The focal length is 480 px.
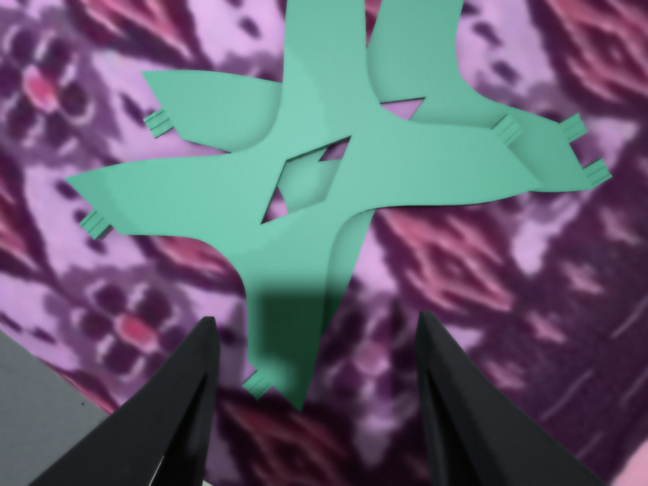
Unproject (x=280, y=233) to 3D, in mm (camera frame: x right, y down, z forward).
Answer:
(-16, -4, 182)

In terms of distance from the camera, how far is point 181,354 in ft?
0.376

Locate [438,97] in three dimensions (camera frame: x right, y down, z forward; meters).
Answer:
(0.044, -0.055, 0.184)

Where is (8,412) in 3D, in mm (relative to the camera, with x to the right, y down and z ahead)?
(-313, 168, 478)

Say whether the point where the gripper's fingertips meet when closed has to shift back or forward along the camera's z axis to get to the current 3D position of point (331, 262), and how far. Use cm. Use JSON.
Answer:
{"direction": "forward", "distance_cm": 5.2}

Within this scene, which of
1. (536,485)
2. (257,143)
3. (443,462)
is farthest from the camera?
(257,143)

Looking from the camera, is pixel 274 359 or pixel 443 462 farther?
pixel 274 359

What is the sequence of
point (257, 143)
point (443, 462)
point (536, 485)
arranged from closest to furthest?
point (536, 485)
point (443, 462)
point (257, 143)

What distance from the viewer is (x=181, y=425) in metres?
0.123

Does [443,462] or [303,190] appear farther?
[303,190]

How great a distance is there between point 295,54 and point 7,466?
1.719ft

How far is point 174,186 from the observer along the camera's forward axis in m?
0.181

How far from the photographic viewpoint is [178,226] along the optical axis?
0.182m

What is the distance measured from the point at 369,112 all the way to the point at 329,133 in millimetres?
17

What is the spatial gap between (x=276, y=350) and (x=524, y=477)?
0.121 meters

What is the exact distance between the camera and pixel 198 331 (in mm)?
125

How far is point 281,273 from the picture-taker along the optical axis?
0.184 meters

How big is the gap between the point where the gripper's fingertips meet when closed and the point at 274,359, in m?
0.057

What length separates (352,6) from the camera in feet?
0.573

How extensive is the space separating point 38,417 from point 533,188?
0.507 metres

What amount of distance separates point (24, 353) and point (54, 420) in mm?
73

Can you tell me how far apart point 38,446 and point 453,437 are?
1.660 ft

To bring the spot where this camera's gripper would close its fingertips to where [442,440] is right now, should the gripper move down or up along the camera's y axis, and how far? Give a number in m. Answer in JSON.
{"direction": "down", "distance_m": 0.024}

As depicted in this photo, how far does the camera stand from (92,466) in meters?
0.082

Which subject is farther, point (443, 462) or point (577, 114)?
point (577, 114)

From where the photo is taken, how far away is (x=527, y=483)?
7.5 centimetres

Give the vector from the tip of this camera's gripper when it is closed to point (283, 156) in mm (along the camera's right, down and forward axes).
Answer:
(-13, -56, 43)
